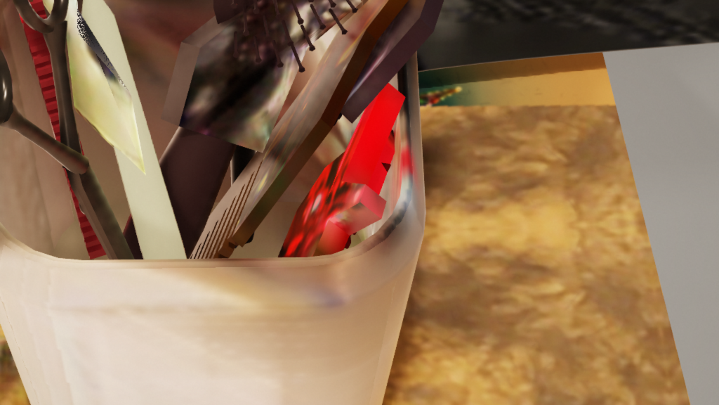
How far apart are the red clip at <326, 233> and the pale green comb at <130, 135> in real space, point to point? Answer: 70 millimetres
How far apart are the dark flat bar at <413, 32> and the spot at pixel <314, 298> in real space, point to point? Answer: 67 millimetres
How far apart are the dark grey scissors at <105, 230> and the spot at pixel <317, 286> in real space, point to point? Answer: 78 millimetres
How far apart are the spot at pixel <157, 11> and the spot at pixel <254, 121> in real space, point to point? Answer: 38 millimetres
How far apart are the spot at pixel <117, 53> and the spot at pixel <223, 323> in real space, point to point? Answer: 83 millimetres
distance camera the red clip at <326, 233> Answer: 568 millimetres
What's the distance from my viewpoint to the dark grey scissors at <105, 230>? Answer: 608 millimetres
